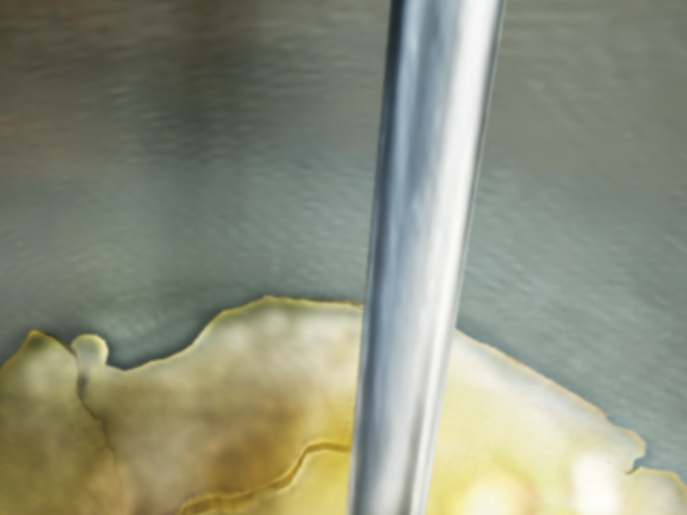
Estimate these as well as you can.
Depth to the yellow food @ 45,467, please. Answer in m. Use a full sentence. Seen from the camera, the yellow food @ 45,467 lies at a depth of 0.187 m.
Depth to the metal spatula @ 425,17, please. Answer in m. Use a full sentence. Seen from the camera, the metal spatula @ 425,17 lies at a depth of 0.071 m.
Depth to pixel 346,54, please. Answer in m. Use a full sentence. Seen from the camera, pixel 346,54 lies at a depth of 0.139 m.
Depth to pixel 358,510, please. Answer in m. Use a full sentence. Seen from the camera, pixel 358,510 lies at a depth of 0.102 m.
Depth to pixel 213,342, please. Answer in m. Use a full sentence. Seen from the camera, pixel 213,342 lies at a depth of 0.181 m.
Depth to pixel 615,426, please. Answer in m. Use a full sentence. Seen from the camera, pixel 615,426 lies at a depth of 0.195 m.
